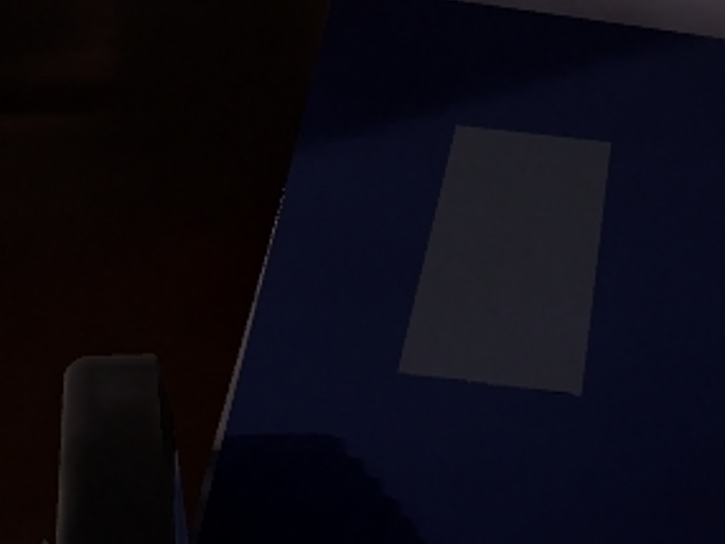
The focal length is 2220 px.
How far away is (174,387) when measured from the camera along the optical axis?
26.8 centimetres

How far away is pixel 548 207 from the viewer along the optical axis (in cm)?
20.0

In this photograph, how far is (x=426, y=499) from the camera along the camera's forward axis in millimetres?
172

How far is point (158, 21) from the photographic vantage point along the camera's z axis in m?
0.319

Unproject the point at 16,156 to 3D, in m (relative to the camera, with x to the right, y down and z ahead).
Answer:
(-0.046, -0.016, 0.296)

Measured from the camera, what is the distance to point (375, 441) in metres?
0.176

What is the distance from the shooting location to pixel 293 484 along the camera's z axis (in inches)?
6.77

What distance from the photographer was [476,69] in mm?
215

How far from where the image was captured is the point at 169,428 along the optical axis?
14.8cm

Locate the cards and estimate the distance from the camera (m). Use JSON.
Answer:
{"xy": [558, 245], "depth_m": 0.196}

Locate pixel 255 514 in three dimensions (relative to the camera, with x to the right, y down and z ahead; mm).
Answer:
(-8, 19, 169)
